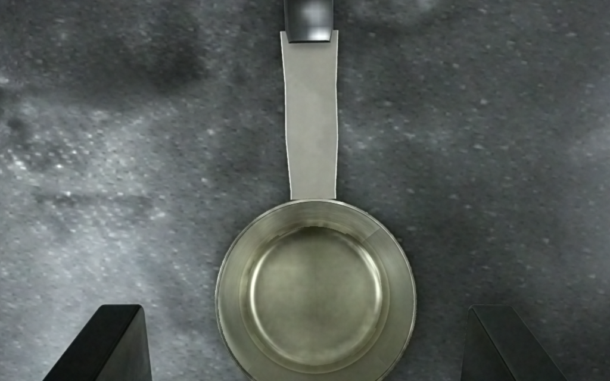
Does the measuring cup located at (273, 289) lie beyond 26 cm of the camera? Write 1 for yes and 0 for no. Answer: 0
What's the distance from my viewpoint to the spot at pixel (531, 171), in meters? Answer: Somewhere near 0.128 m.
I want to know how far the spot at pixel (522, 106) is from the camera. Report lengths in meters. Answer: Roughly 0.127 m.
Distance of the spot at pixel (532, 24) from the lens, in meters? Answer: Close to 0.125 m.
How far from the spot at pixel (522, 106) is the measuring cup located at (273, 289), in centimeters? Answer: Straight line: 8.1 cm.
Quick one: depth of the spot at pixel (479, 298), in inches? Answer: It's roughly 5.2 in from the lens.
